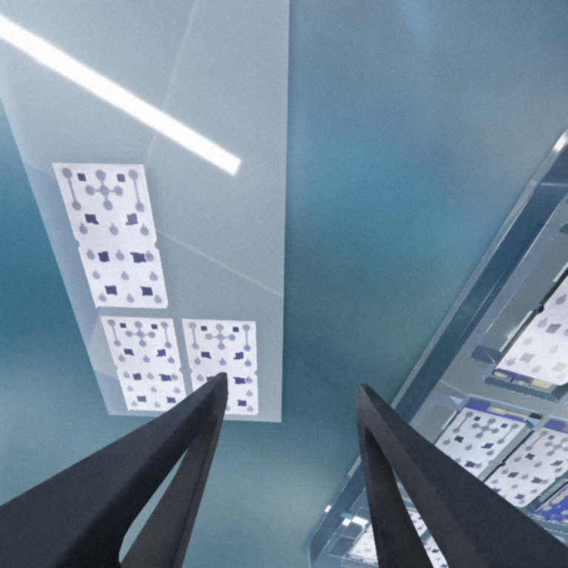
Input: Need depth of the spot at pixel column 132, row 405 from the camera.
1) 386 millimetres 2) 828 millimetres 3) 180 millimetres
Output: 3) 180 millimetres
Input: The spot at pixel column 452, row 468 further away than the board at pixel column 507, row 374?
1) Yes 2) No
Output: 2) No
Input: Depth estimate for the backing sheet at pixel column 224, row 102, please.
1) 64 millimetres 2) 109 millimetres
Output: 2) 109 millimetres
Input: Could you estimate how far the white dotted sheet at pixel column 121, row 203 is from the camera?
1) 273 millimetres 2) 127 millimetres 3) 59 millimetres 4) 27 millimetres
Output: 2) 127 millimetres
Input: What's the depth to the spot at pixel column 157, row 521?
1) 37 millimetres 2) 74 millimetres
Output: 2) 74 millimetres
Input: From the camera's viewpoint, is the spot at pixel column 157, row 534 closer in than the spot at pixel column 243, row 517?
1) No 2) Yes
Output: 2) Yes
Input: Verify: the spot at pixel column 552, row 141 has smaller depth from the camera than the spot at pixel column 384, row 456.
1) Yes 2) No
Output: 2) No
